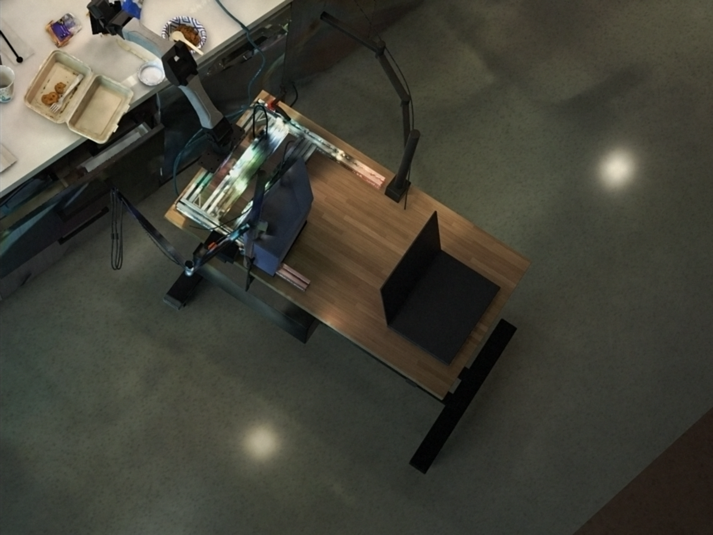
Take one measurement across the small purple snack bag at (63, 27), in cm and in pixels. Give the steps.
Physical size ≈ 11.6 cm
Opposite edges: (50, 38), (76, 18)
Apparent size = sqrt((76 - 50)^2 + (38 - 18)^2) = 33 px
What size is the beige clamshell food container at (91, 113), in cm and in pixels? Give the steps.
Physical size ≈ 31.6 cm
Opposite edges: (36, 73), (119, 120)
Apparent size = sqrt((119 - 36)^2 + (120 - 73)^2) = 95 px
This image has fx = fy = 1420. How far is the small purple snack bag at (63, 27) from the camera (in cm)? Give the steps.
Depth = focal length * physical size / apparent size = 1420 * 11.6 / 33 = 499.2 cm
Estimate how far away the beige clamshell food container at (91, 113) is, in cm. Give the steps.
Depth = focal length * physical size / apparent size = 1420 * 31.6 / 95 = 472.3 cm
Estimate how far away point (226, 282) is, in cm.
530.7
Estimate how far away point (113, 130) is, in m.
4.746
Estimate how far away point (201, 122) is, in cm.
474.1
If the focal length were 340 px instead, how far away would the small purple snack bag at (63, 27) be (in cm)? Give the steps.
Depth = focal length * physical size / apparent size = 340 * 11.6 / 33 = 119.5 cm
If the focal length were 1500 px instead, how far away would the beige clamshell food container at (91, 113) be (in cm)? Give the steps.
Depth = focal length * physical size / apparent size = 1500 * 31.6 / 95 = 498.9 cm
